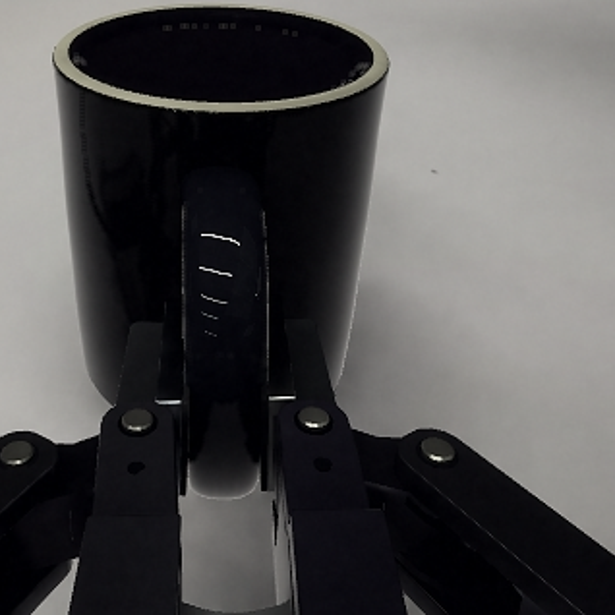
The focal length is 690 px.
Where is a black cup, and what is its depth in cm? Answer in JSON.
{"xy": [256, 109], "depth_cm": 13.6}
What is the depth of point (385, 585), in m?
0.080
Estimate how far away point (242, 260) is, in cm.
11.8
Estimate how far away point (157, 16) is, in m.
0.196
